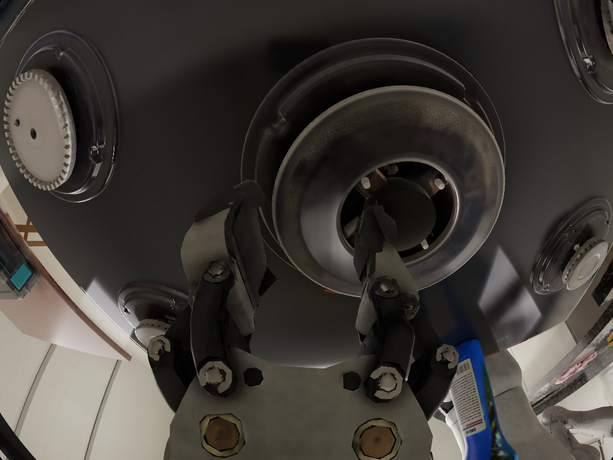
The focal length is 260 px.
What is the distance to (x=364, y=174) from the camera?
0.389 feet

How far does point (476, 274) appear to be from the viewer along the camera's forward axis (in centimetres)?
21.6

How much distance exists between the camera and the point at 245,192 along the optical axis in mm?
96

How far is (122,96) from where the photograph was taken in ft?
0.414

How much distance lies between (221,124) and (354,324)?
0.225 m

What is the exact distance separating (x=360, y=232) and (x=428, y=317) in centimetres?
20.5

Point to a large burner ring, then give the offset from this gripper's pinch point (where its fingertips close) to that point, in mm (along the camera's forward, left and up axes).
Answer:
[305, 175], offset (-10, 3, 17)

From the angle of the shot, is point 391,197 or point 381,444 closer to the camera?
point 381,444

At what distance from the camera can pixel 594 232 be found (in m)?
0.168

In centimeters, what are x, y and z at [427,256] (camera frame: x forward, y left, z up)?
(14.9, -7.4, -1.6)

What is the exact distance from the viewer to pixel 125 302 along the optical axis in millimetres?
243

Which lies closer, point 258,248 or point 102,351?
point 258,248

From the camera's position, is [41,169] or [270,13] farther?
[41,169]

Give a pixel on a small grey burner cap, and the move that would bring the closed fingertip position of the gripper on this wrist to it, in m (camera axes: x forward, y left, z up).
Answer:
[591, 259], offset (0.034, -0.310, -0.040)

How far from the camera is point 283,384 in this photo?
60mm

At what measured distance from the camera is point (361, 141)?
109 millimetres

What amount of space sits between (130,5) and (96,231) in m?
0.195

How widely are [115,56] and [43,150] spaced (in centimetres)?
9.0

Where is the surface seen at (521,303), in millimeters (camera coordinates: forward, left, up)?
(252, -278, -95)
